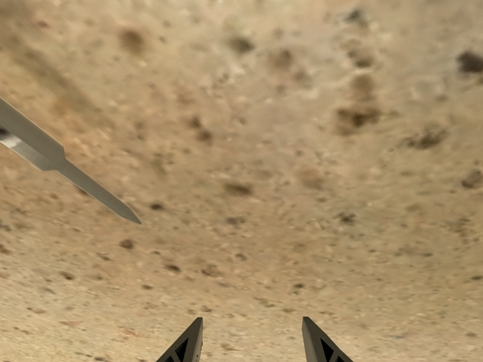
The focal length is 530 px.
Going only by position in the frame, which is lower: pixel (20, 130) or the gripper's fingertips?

the gripper's fingertips

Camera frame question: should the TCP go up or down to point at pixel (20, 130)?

up

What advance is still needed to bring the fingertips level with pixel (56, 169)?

about 2.3 cm

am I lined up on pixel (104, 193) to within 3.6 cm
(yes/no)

no

